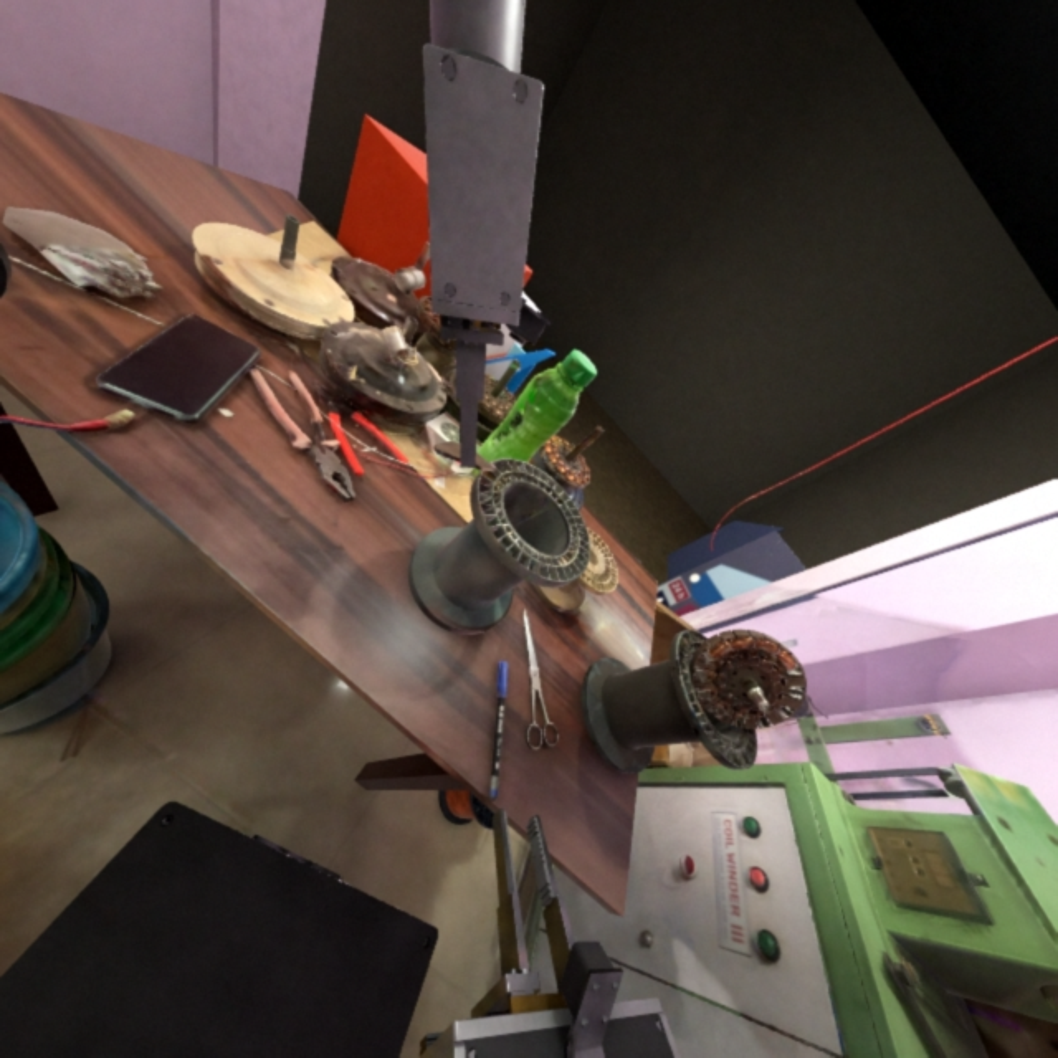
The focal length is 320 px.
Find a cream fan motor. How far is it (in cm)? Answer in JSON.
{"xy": [305, 305], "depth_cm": 46.1}
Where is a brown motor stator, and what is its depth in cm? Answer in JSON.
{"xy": [748, 660], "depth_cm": 38.3}
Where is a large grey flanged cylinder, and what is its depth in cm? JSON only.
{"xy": [534, 538], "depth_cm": 41.9}
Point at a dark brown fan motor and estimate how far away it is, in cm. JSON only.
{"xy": [390, 374], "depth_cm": 47.2}
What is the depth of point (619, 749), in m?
0.453
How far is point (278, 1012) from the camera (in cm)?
43.3
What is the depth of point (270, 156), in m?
1.006
